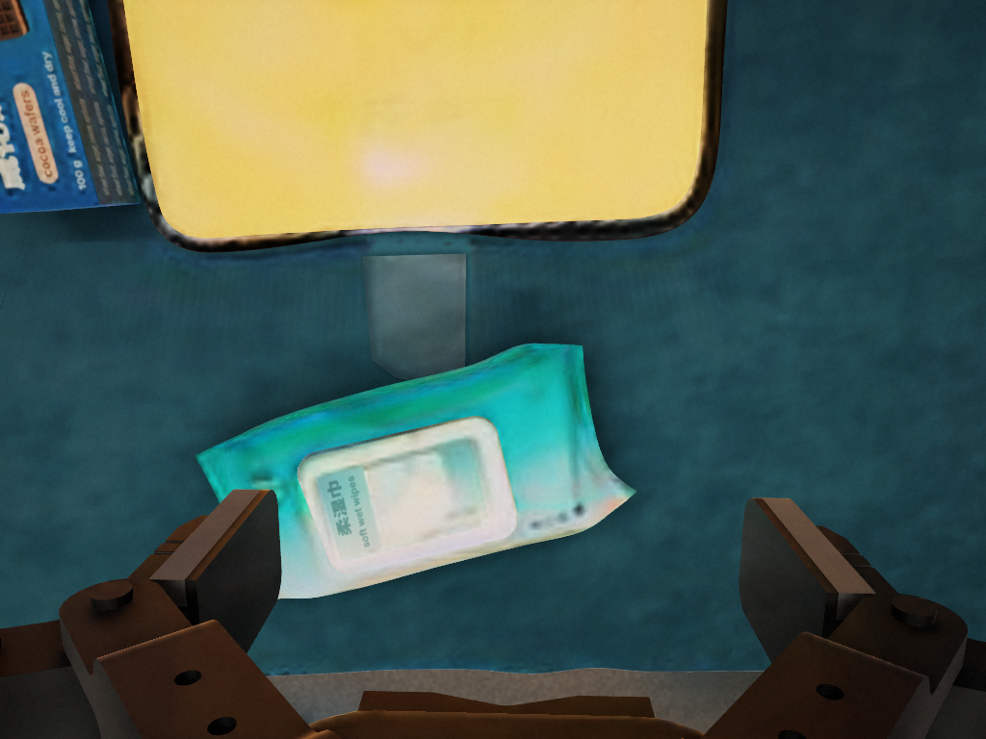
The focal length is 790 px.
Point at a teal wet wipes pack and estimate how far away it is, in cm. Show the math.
Position in the image: (355, 522)
Edges: (389, 385), (442, 565)
Apparent size = √((442 − 389)² + (565 − 385)²) = 188 px
Physical size ≈ 9.8 cm
Depth = focal length × physical size ÷ apparent size = 790 × 9.8 ÷ 188 = 41.2 cm
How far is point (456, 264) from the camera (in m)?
0.41
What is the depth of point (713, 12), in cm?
38.1
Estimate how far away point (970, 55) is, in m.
0.39
